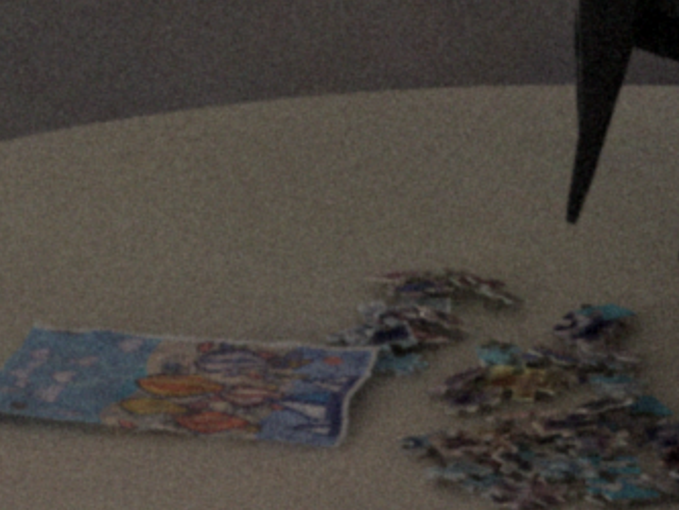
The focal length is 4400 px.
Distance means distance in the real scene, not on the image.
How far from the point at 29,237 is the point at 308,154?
0.516 ft

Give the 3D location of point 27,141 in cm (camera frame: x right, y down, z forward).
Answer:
(-13.0, -4.7, 183.6)

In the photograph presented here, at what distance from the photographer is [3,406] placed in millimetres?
1514

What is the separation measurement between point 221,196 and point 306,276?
10.8cm

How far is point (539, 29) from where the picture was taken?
215.7cm

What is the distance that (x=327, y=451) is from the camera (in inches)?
58.42

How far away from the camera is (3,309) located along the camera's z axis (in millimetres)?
1627

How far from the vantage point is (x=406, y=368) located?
5.110 feet

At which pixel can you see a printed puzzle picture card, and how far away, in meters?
(302, 384), 1.536 meters

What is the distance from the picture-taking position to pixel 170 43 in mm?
2084

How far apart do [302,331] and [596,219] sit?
0.585ft

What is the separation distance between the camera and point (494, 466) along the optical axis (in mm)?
1464

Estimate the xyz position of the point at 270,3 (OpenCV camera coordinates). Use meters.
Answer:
(-0.033, -0.120, 2.098)

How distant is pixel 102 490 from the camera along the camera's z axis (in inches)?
57.03

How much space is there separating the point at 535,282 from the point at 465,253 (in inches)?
1.69
